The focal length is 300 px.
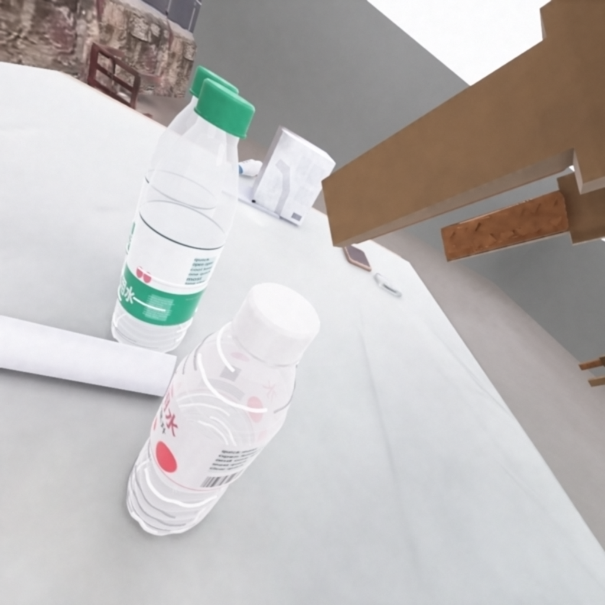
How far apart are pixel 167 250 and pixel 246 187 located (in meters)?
0.64

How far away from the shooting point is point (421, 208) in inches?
1.79

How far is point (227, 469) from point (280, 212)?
681 millimetres

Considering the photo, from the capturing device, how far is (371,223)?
0.05 metres

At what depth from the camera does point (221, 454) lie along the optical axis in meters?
0.13

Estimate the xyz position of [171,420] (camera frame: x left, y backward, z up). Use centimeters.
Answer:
(5.9, -13.5, -5.3)

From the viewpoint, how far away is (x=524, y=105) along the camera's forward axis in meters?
0.04

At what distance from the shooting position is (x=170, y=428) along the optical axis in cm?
13.6

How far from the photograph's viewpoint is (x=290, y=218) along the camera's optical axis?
0.76m

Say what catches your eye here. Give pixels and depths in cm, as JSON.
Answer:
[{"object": "long white roll", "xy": [156, 367], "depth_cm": 23.6}, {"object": "box-shaped container", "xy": [279, 193], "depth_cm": 72.3}, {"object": "green-capped water bottle", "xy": [208, 177], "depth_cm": 19.4}, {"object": "phone", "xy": [355, 259], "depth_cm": 78.3}]

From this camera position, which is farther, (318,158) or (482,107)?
(318,158)

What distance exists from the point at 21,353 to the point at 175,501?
0.14m

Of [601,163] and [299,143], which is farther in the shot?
[299,143]

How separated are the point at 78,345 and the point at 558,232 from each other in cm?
27.6

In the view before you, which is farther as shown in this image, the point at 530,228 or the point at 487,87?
the point at 530,228

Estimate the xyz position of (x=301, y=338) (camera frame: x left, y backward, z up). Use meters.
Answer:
(0.001, -0.115, -0.014)

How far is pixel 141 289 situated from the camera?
9.05 inches

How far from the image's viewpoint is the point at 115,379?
22.4cm
